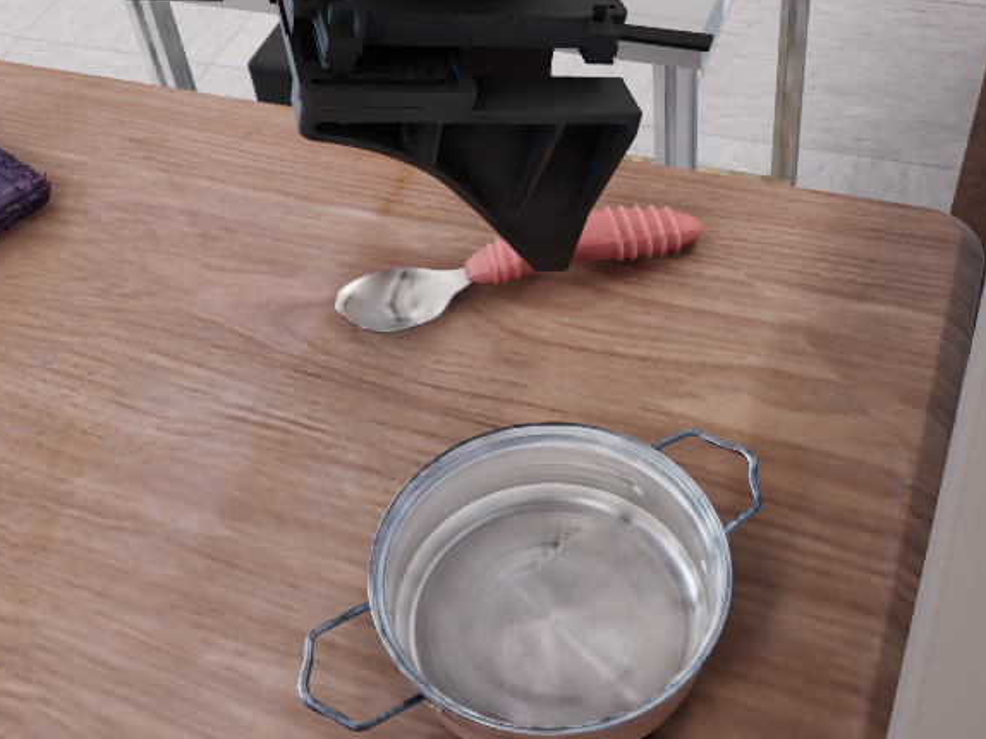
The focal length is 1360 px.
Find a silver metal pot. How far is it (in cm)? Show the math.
Position in the image: (550, 540)
Endpoints: (367, 572), (731, 591)
Span in the image = √((731 - 367)² + (591 - 572)²) = 364 px
Actual span ≈ 10.0 cm
Distance = focal length · actual span / span in the image = 1360 · 10.0 / 364 = 37.4 cm
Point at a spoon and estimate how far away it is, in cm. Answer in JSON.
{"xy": [407, 287], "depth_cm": 50.1}
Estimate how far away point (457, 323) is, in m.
0.487
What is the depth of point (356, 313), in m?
0.489
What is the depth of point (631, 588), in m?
0.398
